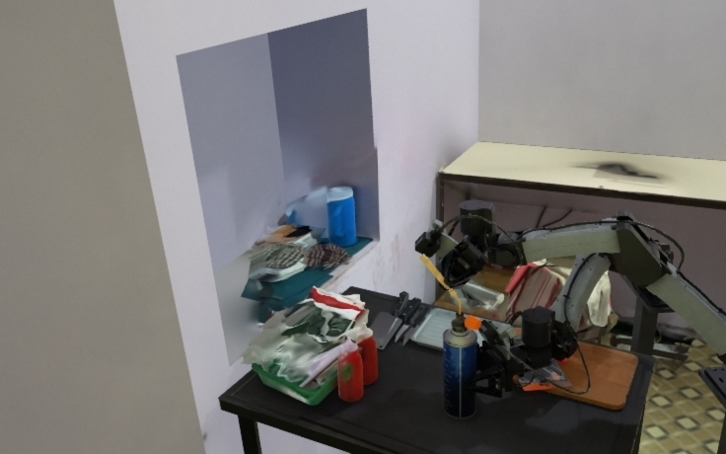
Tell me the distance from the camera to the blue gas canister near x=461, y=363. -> The blue gas canister near x=461, y=363 sits about 1.26 m away.
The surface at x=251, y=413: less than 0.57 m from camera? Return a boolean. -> false
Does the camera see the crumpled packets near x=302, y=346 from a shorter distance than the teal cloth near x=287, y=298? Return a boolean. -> true
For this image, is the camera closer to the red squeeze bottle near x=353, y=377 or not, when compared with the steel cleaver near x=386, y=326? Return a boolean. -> true
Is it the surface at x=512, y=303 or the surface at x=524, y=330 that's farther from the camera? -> I think the surface at x=512, y=303.
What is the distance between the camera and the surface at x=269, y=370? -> The depth is 1.42 m.
